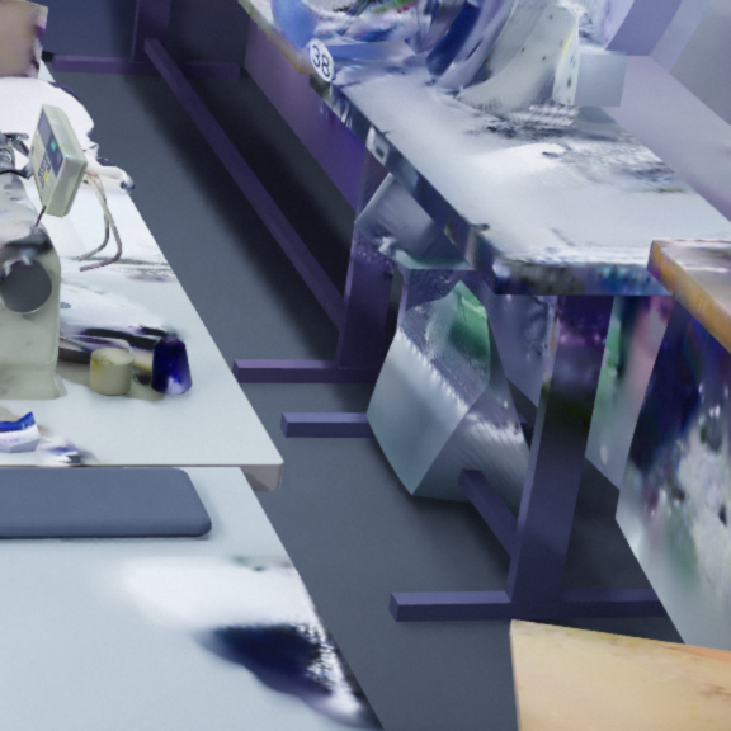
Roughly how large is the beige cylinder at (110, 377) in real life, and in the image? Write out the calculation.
Actual span ≈ 7.0 cm
Endpoints: (109, 395), (113, 347)
Apparent span = √((113 - 109)² + (395 - 347)²) = 48 px
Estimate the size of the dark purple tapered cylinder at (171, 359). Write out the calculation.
Actual span ≈ 8.1 cm
Endpoints: (171, 336), (171, 394)
Apparent span = 394 - 336 = 58 px
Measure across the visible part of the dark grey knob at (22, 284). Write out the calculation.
Actual span ≈ 7.6 cm
Endpoints: (22, 256), (22, 313)
Apparent span = 313 - 256 = 57 px
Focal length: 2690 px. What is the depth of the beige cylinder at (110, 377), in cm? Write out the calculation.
Distance = focal length × actual span / apparent span = 2690 × 7.0 / 48 = 392.3 cm
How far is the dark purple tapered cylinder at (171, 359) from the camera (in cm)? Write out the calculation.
Distance = focal length × actual span / apparent span = 2690 × 8.1 / 58 = 375.7 cm
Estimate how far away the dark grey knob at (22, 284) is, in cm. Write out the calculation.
Distance = focal length × actual span / apparent span = 2690 × 7.6 / 57 = 358.7 cm
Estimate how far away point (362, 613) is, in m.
4.834
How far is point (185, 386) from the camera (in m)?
3.768
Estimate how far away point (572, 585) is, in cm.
503.5
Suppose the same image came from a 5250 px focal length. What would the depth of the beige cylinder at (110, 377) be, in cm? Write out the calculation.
Distance = focal length × actual span / apparent span = 5250 × 7.0 / 48 = 765.6 cm
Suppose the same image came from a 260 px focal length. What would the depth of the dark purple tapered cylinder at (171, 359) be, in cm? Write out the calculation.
Distance = focal length × actual span / apparent span = 260 × 8.1 / 58 = 36.3 cm
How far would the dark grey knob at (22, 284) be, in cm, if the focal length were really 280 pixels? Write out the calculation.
Distance = focal length × actual span / apparent span = 280 × 7.6 / 57 = 37.3 cm
